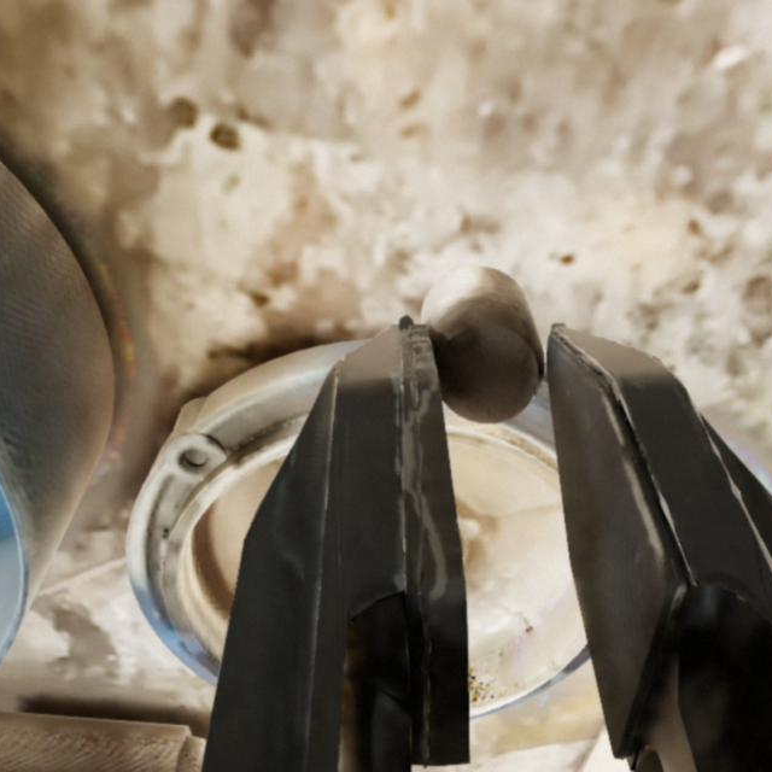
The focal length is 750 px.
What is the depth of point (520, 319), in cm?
9.7
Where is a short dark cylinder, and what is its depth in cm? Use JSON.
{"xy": [497, 322], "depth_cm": 9.5}
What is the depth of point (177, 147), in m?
0.134
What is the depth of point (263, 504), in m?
0.068
